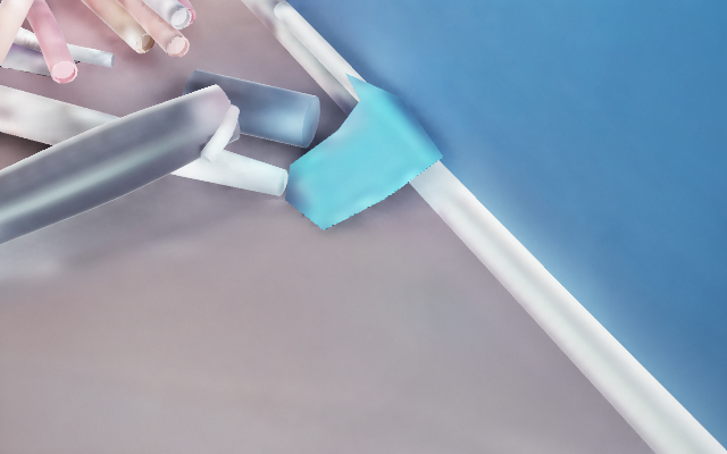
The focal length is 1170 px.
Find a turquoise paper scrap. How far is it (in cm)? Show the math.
Position in the image: (334, 182)
Endpoints: (286, 192), (407, 105)
Size in pixels = sqrt((407 - 286)^2 + (192 - 105)^2) = 149 px
Real size ≈ 3.6 cm
Depth = focal length * real size / size in pixels = 1170 * 3.6 / 149 = 28.3 cm
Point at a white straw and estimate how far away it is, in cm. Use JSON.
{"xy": [317, 44], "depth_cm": 29.8}
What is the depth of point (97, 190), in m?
0.251
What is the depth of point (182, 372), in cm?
23.0
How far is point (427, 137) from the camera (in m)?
0.269
